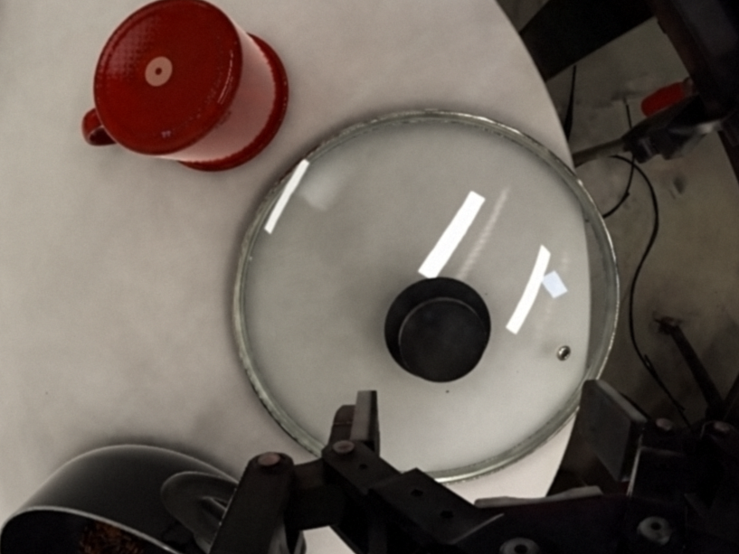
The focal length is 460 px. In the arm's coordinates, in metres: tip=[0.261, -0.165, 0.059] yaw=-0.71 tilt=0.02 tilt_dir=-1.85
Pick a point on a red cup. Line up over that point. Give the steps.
Red cup: at (175, 54)
Going straight down, the gripper lands at: (453, 345)
Offset right in the image ≈ -0.124 m
Offset up in the image ≈ 0.146 m
Image right, in the arm's axes = (cos(yaw), sin(yaw)) = (cos(-0.71), sin(-0.71)) = (0.758, -0.652)
Image up, in the arm's axes = (-sin(yaw), cos(yaw)) = (0.652, 0.758)
Move = offset right × image right + offset up × image up = -0.124 × (0.758, -0.652) + 0.146 × (0.652, 0.758) = (0.001, 0.192) m
New position = tip + move = (0.261, -0.165) + (0.001, 0.192) = (0.262, 0.027) m
Length of the move = √(0.001² + 0.192²) = 0.192 m
Lined up before moving (within 0.02 m)? 0.192 ≥ 0.02, so no
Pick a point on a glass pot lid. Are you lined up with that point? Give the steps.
Glass pot lid: at (478, 271)
Going straight down, the gripper lands at: (453, 345)
Offset right in the image ≈ 0.019 m
Offset up in the image ≈ 0.031 m
Image right, in the arm's axes = (cos(yaw), sin(yaw)) = (cos(-0.71), sin(-0.71)) = (0.758, -0.652)
Image up, in the arm's axes = (-sin(yaw), cos(yaw)) = (0.652, 0.758)
Move = offset right × image right + offset up × image up = 0.019 × (0.758, -0.652) + 0.031 × (0.652, 0.758) = (0.035, 0.011) m
New position = tip + move = (0.261, -0.165) + (0.035, 0.011) = (0.296, -0.154) m
Length of the move = √(0.035² + 0.011²) = 0.037 m
Lined up (within 0.02 m)? 0.037 ≥ 0.02, so no
